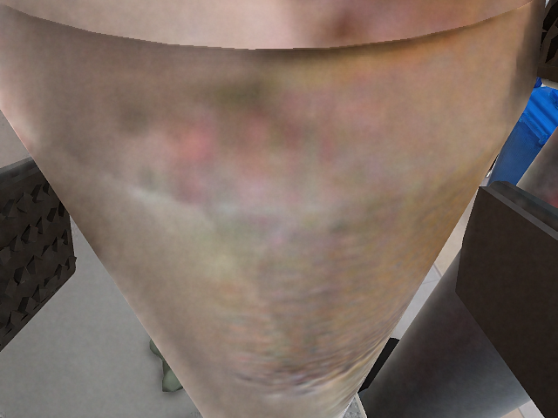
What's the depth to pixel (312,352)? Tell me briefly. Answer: About 64 millimeters from the camera.
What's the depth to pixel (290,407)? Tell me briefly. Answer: About 89 millimeters from the camera.
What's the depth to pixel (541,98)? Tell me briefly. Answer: About 1260 millimeters from the camera.
